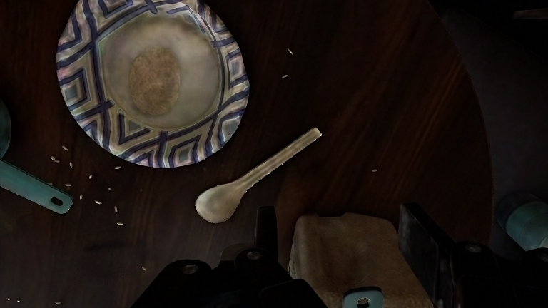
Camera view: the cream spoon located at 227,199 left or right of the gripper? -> left
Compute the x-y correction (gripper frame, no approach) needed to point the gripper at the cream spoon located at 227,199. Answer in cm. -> 6.7 to the left, then 7.4 down
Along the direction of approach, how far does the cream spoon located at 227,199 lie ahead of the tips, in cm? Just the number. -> 21.3
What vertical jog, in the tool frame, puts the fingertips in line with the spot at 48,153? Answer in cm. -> 2.6 down
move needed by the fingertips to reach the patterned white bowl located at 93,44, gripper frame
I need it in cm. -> 16.7 to the left, then 7.3 up, then 18.1 forward
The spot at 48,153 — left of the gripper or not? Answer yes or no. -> Yes
